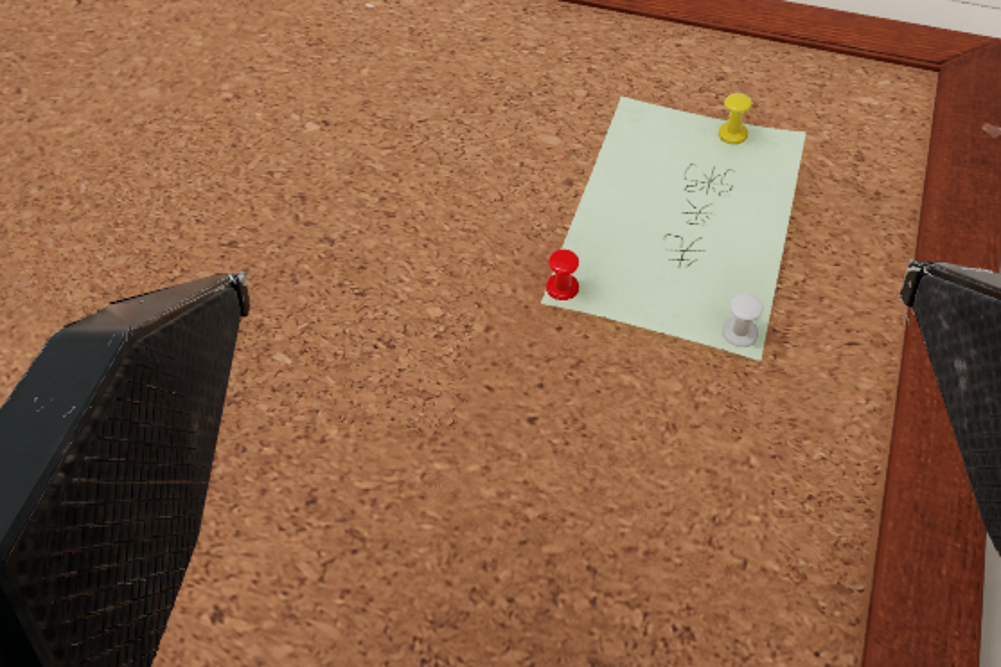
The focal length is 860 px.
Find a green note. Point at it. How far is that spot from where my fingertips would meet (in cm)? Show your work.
Where the fingertips would meet: at (574, 286), depth ≈ 10.8 cm
Green note: at (676, 223), depth ≈ 21.6 cm
Ahead = object depth − fingertip depth = 21.6 − 10.8 = 10.8 cm
Right of the fingertips ≈ 3.7 cm
Down from the fingertips ≈ -1.4 cm
Straight-line distance = √(ahead² + right² + down²) = √(10.8² + 3.7² + (-1.4)²) = 11.5 cm
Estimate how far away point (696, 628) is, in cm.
15.7
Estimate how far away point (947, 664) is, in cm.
14.8
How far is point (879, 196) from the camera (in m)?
0.219
